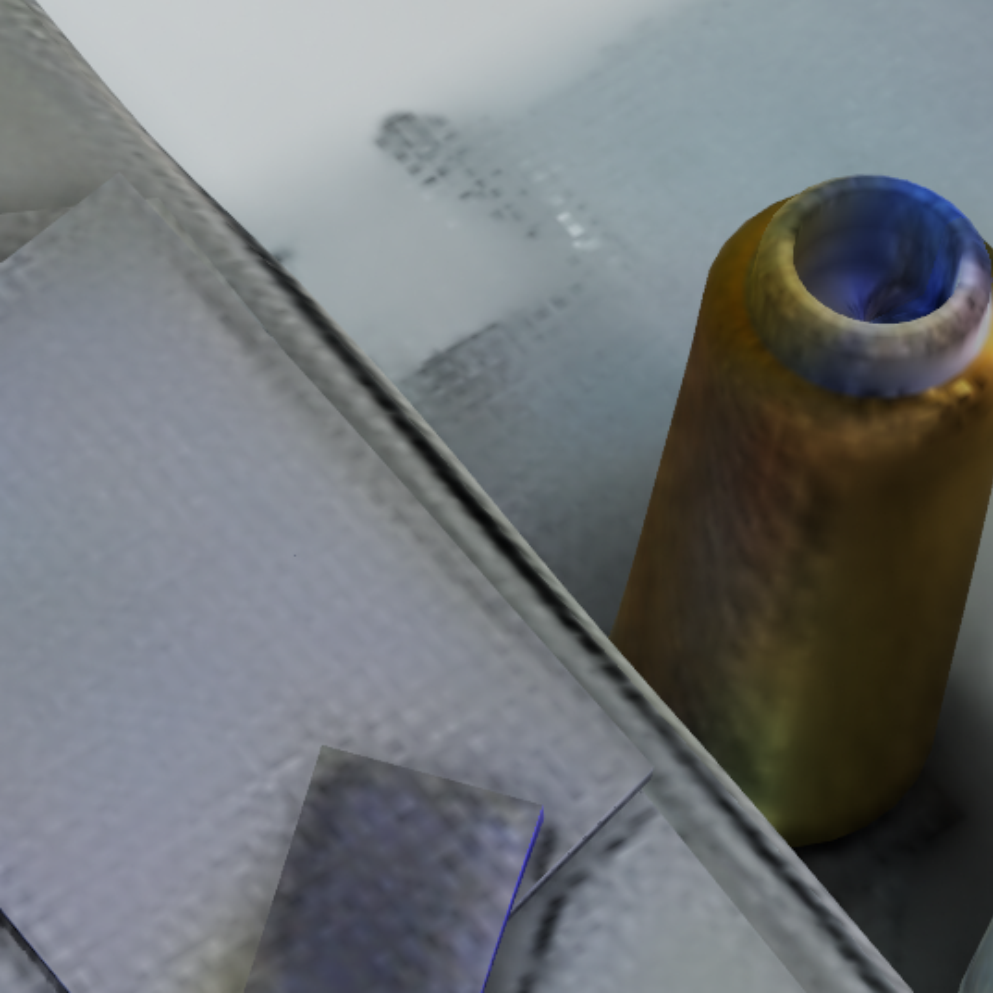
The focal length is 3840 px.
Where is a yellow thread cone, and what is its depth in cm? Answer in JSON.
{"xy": [823, 502], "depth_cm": 47.5}
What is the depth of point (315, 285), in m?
0.592
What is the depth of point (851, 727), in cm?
51.6
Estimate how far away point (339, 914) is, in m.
0.295
